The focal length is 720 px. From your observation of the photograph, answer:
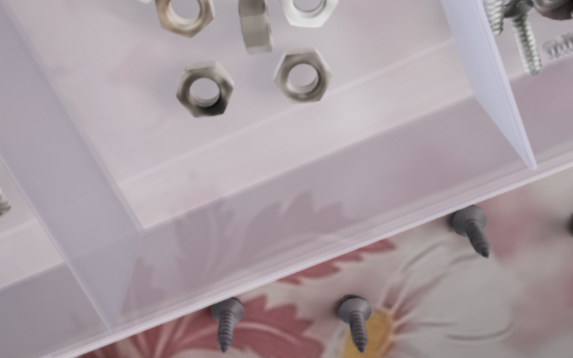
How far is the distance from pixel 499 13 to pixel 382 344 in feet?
0.29

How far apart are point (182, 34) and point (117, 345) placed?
0.08m

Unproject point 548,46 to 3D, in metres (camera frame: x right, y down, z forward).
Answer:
(0.052, -0.026, 0.143)

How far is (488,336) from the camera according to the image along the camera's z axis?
182 mm

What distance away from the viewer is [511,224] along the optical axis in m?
0.17

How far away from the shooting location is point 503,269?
0.17 meters

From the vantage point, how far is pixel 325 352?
0.600ft

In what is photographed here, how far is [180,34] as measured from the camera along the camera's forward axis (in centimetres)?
13.9

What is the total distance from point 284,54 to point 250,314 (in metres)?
0.07

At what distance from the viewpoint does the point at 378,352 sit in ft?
0.60

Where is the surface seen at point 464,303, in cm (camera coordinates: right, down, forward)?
(4.3, 3.0, 17.7)

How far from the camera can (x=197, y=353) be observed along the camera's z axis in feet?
0.60

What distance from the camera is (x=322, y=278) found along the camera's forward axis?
173 millimetres

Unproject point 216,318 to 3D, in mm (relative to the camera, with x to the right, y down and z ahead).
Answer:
(-17, 33, 175)

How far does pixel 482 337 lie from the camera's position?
0.596 ft
